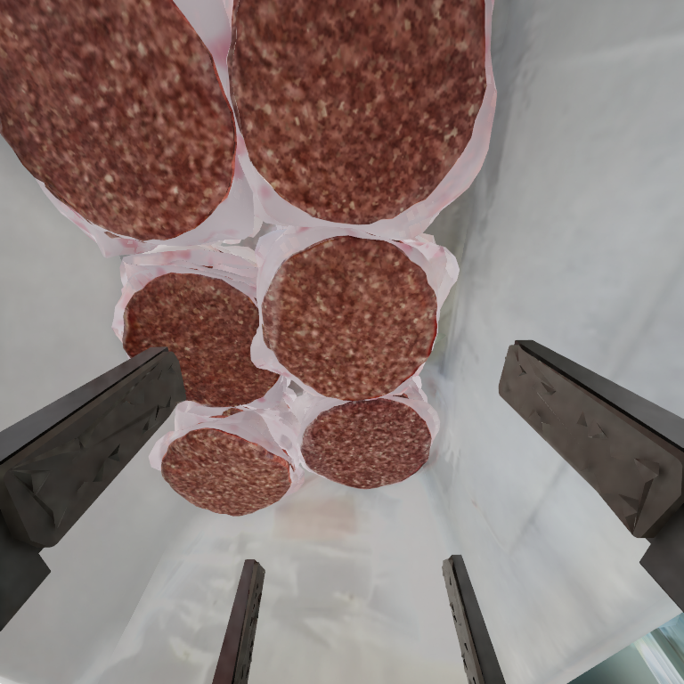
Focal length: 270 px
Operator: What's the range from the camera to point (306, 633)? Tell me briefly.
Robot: The camera is separated from point (306, 633) by 0.217 meters.
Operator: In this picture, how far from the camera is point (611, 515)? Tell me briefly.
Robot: From where the picture was taken, point (611, 515) is about 0.110 meters away.
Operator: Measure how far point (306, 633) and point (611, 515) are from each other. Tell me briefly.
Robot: The segment joining point (306, 633) and point (611, 515) has a length of 0.237 meters.
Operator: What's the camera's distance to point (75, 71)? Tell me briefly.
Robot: Measured from the camera, point (75, 71) is 0.126 meters away.
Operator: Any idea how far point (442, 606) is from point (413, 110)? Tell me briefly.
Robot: As the crow flies, point (442, 606) to point (413, 110) is 0.347 meters.
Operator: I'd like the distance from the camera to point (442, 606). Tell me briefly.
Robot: Point (442, 606) has a depth from the camera of 0.229 meters.
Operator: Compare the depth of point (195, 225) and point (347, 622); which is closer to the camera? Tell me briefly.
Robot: Of point (195, 225) and point (347, 622), the lower depth value goes to point (195, 225).
